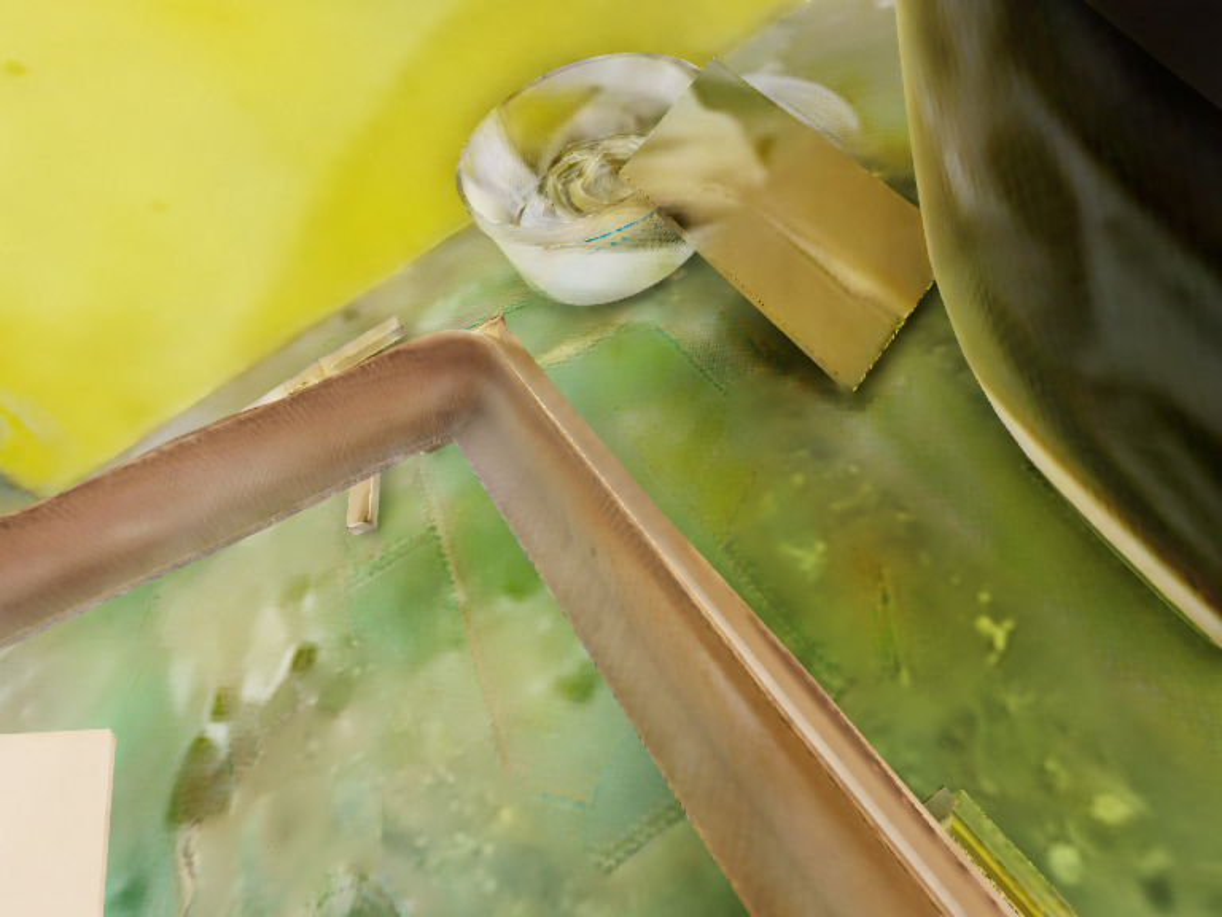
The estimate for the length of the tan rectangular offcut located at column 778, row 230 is 8.5 cm.
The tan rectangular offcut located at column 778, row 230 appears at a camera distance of 20.9 cm.
